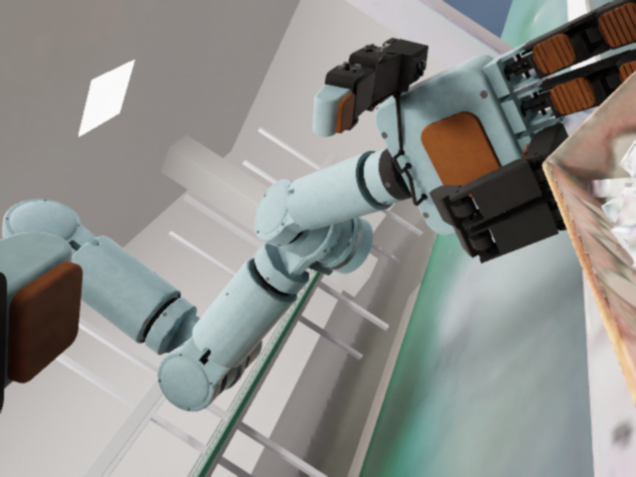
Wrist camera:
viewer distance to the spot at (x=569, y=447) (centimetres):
29.8
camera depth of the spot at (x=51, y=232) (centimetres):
73.8
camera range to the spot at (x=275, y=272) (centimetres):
57.1
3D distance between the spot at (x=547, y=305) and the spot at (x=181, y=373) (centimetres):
40.3
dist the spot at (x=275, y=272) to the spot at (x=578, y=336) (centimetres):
29.5
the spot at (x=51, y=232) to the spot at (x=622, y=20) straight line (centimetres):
67.2
